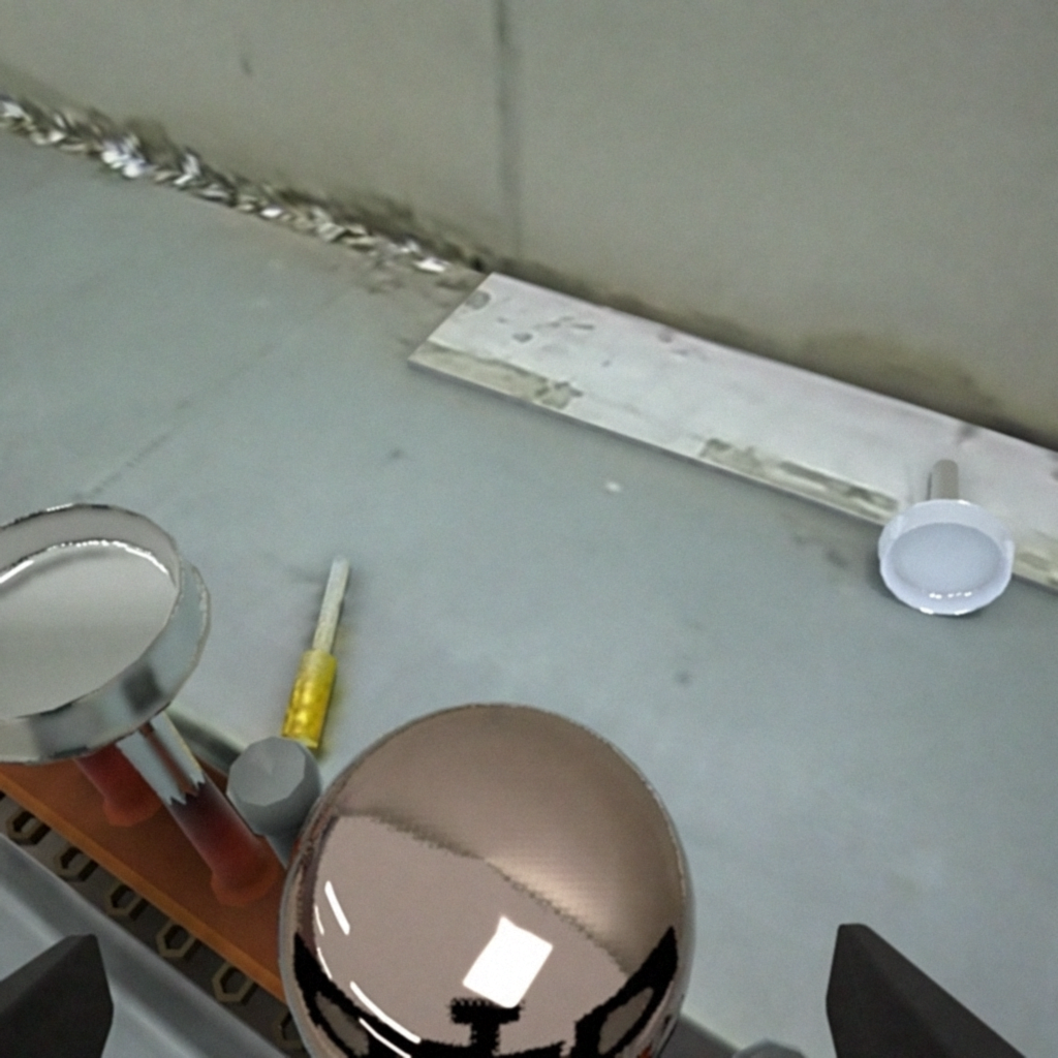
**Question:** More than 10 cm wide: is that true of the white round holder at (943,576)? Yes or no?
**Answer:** No.

